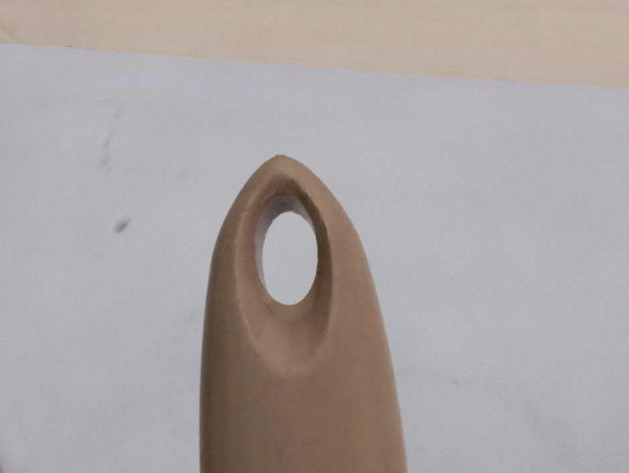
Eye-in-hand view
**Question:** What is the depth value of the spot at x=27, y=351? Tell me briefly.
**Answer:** Approximately 0.287 metres.

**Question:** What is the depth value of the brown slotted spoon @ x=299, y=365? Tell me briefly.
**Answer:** Approximately 0.085 metres.

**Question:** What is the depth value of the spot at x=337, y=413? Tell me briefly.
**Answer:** Approximately 0.083 metres.

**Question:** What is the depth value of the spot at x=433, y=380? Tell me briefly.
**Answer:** Approximately 0.259 metres.

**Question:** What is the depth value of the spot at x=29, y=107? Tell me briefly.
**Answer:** Approximately 0.355 metres.

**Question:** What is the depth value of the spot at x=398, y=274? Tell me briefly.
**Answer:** Approximately 0.282 metres.

